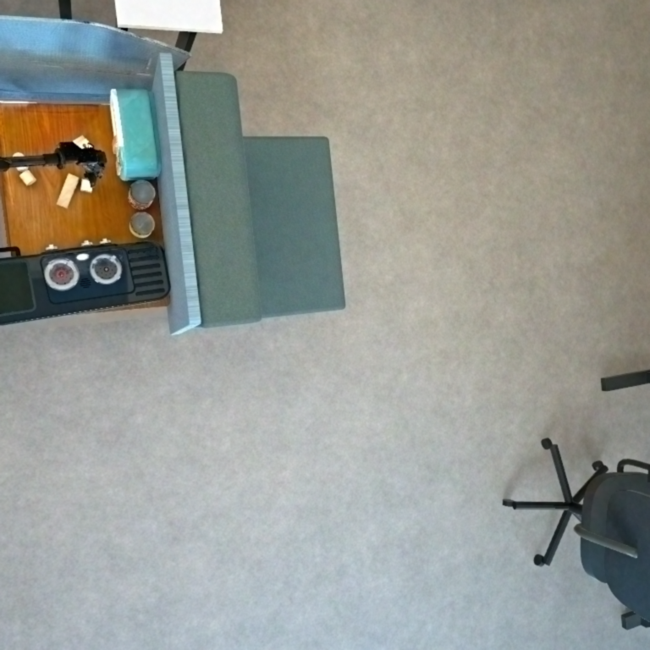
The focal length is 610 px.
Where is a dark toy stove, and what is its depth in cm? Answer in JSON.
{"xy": [45, 283], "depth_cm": 165.7}
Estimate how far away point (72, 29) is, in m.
1.645
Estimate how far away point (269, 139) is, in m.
2.205
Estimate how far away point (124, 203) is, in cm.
177.1
